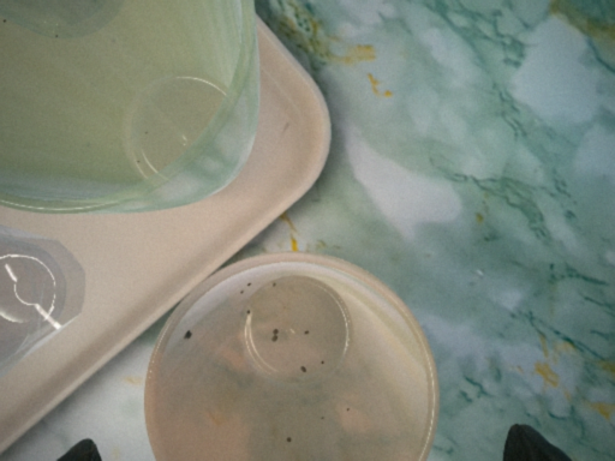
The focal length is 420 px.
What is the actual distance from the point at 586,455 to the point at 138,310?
0.205 meters

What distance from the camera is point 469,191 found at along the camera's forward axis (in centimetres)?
18.6

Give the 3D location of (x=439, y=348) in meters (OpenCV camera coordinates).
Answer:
(0.058, 0.052, 0.184)

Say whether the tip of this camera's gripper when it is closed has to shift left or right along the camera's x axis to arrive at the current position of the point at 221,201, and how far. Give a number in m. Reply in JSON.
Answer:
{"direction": "left", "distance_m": 0.036}

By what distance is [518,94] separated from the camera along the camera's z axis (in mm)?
187

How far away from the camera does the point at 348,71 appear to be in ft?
0.610

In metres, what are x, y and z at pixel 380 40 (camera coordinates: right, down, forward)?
(0.032, -0.084, 0.186)

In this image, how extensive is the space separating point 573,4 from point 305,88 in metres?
0.128

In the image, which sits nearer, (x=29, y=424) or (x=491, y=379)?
(x=29, y=424)

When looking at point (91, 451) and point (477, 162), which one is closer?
point (91, 451)

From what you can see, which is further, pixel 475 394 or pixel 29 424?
pixel 475 394

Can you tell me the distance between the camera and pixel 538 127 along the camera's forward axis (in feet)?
0.613

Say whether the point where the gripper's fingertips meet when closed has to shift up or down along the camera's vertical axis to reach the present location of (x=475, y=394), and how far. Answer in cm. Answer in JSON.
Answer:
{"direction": "down", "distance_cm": 2.0}

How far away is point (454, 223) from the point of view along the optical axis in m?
0.185

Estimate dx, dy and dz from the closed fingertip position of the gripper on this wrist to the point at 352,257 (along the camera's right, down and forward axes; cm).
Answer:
(2.0, -4.0, 9.1)

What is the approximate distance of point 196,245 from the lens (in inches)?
7.10

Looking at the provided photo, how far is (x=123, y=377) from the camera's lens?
182mm

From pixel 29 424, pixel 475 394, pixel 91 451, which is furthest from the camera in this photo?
pixel 475 394

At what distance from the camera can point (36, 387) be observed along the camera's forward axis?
17.8 centimetres

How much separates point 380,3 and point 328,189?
0.086m

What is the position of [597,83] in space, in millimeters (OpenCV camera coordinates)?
(129, -66, 188)

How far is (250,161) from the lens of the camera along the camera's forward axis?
0.181 metres

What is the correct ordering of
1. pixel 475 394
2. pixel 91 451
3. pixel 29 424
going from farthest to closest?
pixel 475 394 > pixel 29 424 > pixel 91 451

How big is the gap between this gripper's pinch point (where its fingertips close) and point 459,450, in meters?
0.121

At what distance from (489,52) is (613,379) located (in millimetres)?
155

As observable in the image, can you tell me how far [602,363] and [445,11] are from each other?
17.0 cm

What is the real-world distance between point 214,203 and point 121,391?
9.1 centimetres
